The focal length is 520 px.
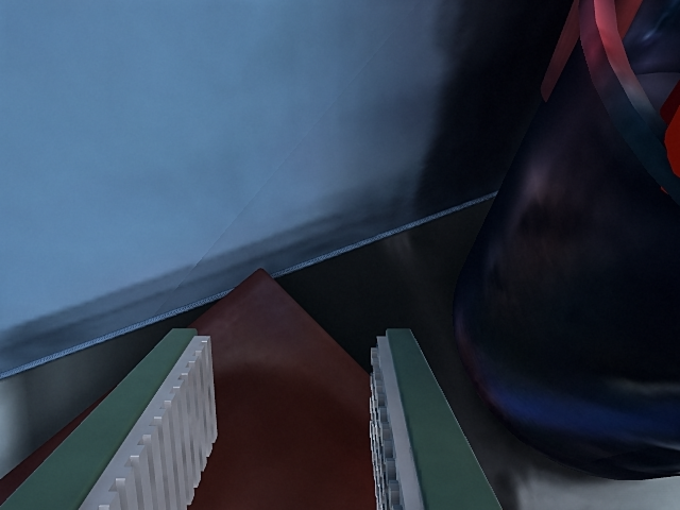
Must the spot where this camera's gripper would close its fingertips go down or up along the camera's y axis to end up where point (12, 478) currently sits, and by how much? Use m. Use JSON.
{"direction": "down", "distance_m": 0.023}

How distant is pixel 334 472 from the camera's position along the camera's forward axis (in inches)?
4.46

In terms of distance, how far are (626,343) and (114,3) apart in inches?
3.31

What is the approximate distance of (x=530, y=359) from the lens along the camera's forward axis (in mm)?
98

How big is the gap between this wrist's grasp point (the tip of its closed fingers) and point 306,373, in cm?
2.4

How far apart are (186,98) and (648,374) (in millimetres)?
83

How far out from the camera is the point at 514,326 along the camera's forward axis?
99 millimetres

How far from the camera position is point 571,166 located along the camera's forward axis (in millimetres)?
70

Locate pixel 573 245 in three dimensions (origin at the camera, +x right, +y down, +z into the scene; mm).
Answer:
(33, -1, 73)

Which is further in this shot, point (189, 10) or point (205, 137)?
point (205, 137)

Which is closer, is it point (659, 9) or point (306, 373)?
point (659, 9)

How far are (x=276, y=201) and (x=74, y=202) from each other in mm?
44

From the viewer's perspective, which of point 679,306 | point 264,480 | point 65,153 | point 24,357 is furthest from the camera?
point 24,357

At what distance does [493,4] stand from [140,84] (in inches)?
2.57

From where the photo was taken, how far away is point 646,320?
6.6 centimetres

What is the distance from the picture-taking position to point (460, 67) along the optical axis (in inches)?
4.27

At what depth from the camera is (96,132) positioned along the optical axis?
0.086 meters

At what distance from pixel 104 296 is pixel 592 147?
11.4 cm

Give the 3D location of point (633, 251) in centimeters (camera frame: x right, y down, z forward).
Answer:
(3.5, 0.0, 6.2)

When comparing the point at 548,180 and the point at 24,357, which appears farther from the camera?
the point at 24,357

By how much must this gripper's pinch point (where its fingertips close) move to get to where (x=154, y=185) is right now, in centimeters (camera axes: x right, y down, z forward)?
(-2.7, -4.0, 0.2)

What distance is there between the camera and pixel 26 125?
0.079 meters

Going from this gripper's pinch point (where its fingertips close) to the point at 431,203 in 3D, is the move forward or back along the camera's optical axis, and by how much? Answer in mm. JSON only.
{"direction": "forward", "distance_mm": 57}

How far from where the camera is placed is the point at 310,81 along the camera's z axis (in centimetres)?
9.5

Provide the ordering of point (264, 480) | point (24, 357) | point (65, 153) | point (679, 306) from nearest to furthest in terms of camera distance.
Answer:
point (679, 306) → point (65, 153) → point (264, 480) → point (24, 357)

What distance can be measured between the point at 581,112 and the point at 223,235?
86mm

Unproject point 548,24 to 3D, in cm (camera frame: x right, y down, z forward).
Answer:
(4.4, -4.8, 10.8)
